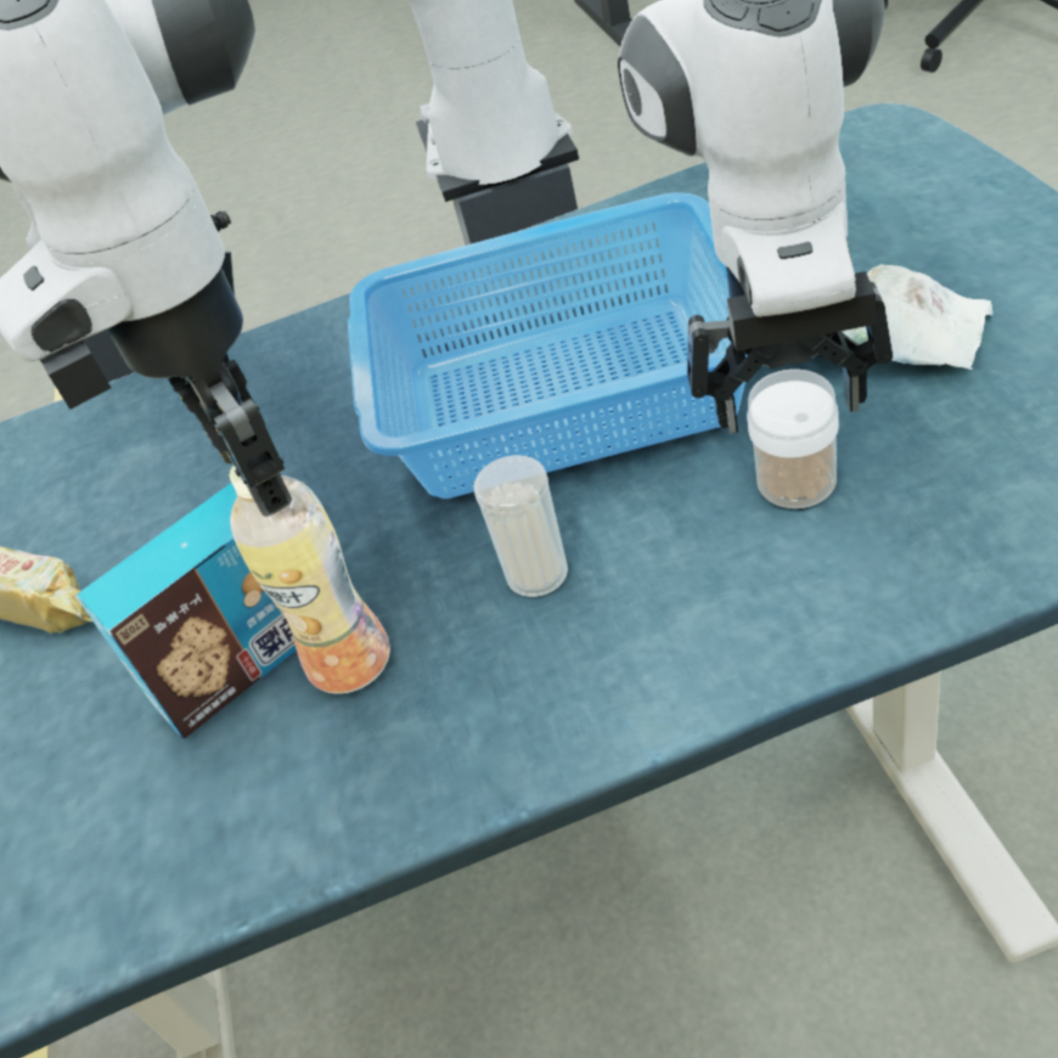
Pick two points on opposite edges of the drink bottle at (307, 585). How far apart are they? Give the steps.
Real span: about 5.7 cm
Edge pixels: (274, 602), (346, 566)
Apparent span = sqrt((346 - 274)^2 + (602 - 566)^2) = 80 px
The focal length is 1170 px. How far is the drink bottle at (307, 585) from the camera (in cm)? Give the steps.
Distance from the camera = focal length * real span / apparent span = 1170 * 5.7 / 80 = 83.4 cm
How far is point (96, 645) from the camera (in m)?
1.011
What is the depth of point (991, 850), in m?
1.456
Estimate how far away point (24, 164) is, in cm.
58.2
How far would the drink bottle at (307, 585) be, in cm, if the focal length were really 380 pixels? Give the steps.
Distance from the camera = focal length * real span / apparent span = 380 * 5.7 / 80 = 27.1 cm
